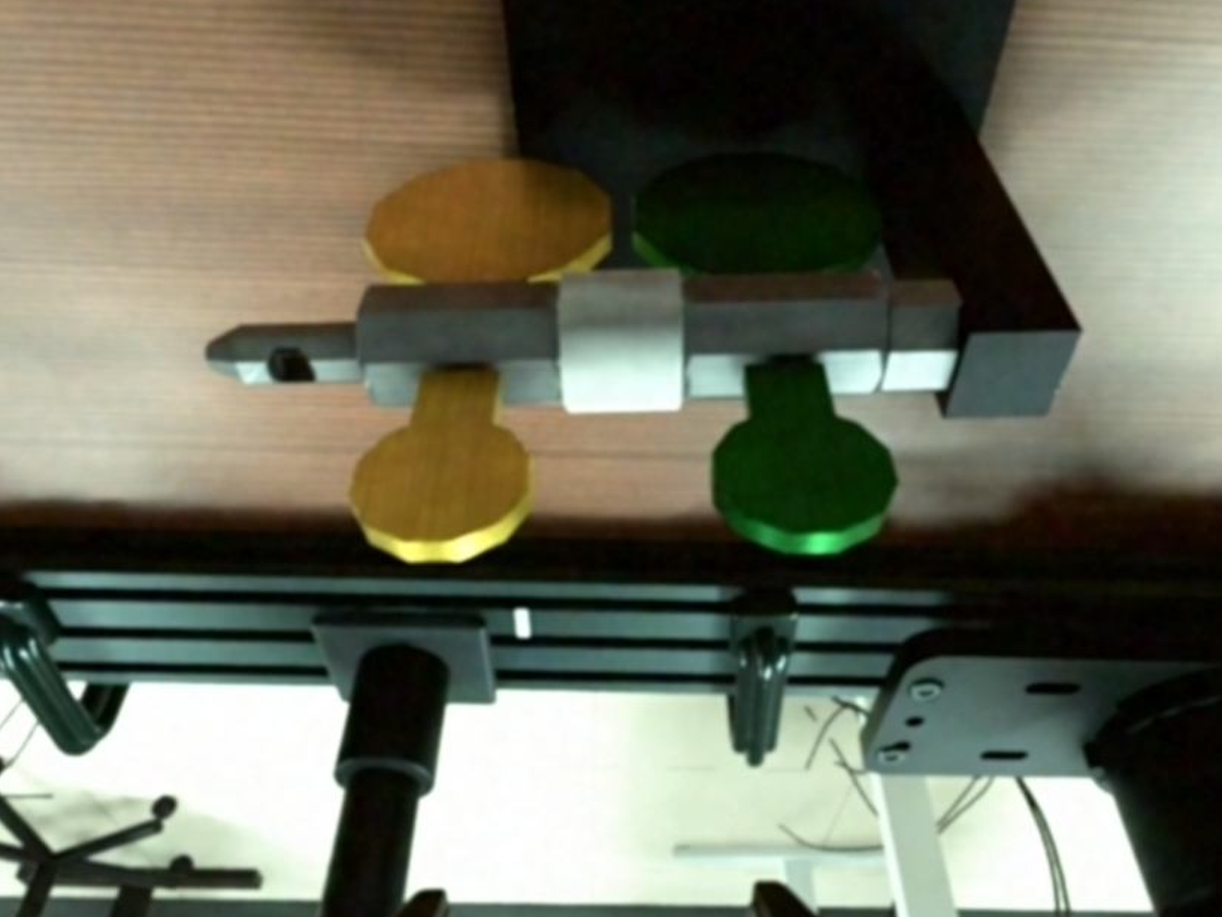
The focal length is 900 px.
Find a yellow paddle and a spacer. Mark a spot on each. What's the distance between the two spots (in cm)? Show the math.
Yellow paddle: at (471, 344), depth: about 13.3 cm
Spacer: at (628, 309), depth: about 13.1 cm
Gap in the image plane: about 2.4 cm
Depth gap = 13.3 - 13.1 = 0.2 cm
Straight-line distance = sqrt(gap in the image plane^2 + depth gap^2) = sqrt(2.4^2 + 0.2^2) = 2.4 cm
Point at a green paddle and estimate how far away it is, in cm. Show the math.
Position in the image: (773, 281)
Edge pixels: (682, 358), (888, 346)
Size in the image = sqrt((888 - 682)^2 + (358 - 346)^2) = 206 px
Real size: about 3.0 cm
Depth = focal length * real size / size in the image = 900 * 3.0 / 206 = 13.1 cm
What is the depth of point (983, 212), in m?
0.15
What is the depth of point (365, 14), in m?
0.17
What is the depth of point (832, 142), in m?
0.18
